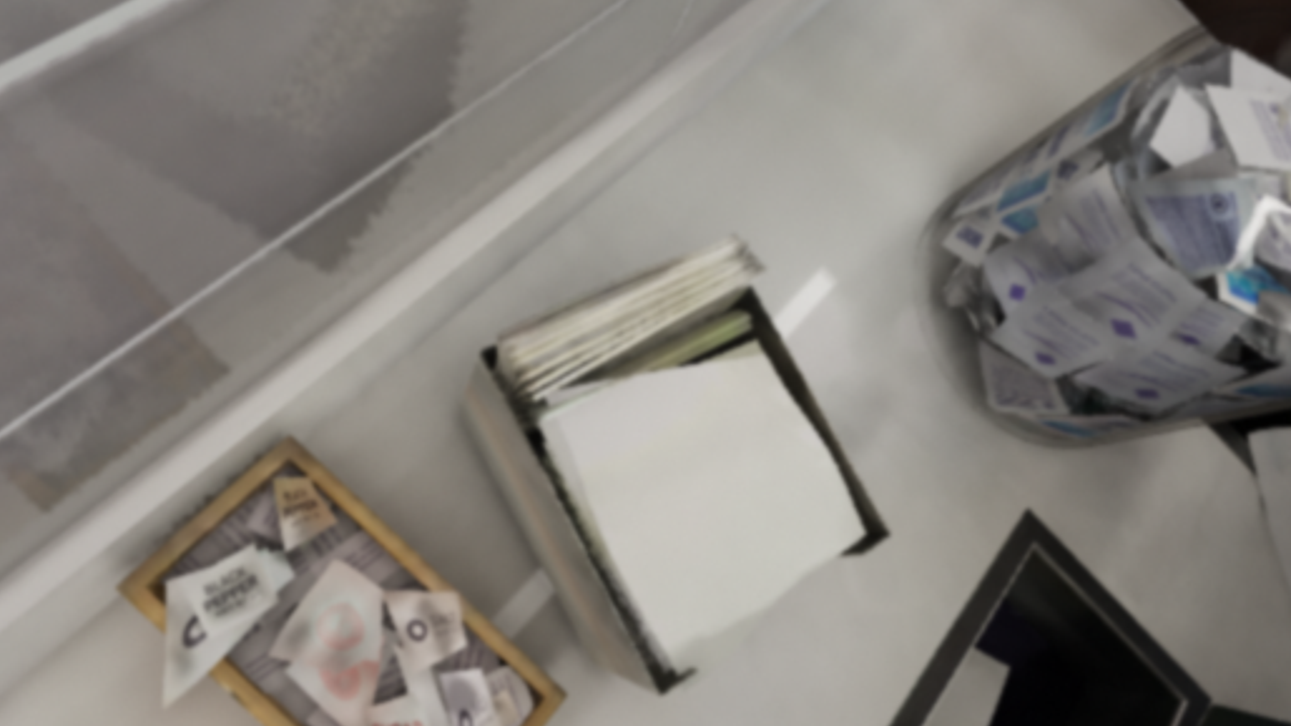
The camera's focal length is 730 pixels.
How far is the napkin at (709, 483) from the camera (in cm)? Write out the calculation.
Actual size: about 11.9 cm
Edges: (654, 372), (771, 605)
Size in the image = sqrt((771 - 654)^2 + (605 - 372)^2) = 261 px
Distance = focal length * actual size / size in the image = 730 * 11.9 / 261 = 33.3 cm
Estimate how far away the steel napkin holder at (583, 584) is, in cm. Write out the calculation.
Actual size: about 17.1 cm
Edges: (467, 379), (663, 695)
Size in the image = sqrt((663 - 467)^2 + (695 - 379)^2) = 372 px
Distance = focal length * actual size / size in the image = 730 * 17.1 / 372 = 33.6 cm
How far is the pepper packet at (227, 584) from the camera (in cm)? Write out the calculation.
Actual size: about 2.7 cm
Edges: (217, 562), (245, 620)
Size in the image = sqrt((245 - 217)^2 + (620 - 562)^2) = 64 px
Distance = focal length * actual size / size in the image = 730 * 2.7 / 64 = 30.8 cm
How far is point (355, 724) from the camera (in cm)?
31.3
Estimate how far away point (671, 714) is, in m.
0.411
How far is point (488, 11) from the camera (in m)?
0.206
